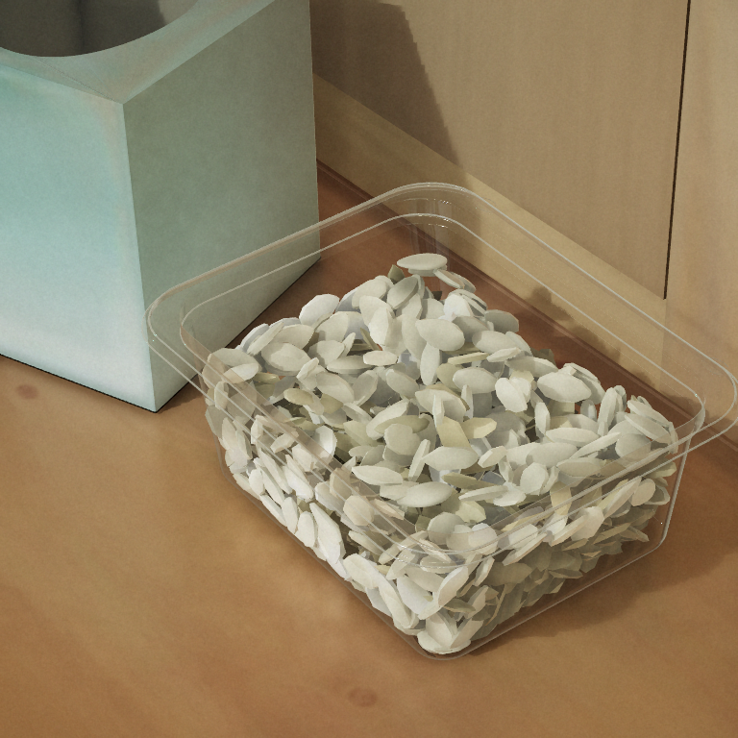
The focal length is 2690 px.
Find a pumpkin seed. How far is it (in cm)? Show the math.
Position in the image: (429, 258)
Endpoints: (397, 261), (446, 261)
Span in pixels = 446 - 397 = 49 px
Actual span ≈ 1.8 cm
Depth = focal length × actual span / span in pixels = 2690 × 1.8 / 49 = 98.8 cm
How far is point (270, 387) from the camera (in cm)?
95.0
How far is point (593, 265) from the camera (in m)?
0.985
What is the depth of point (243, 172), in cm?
99.3
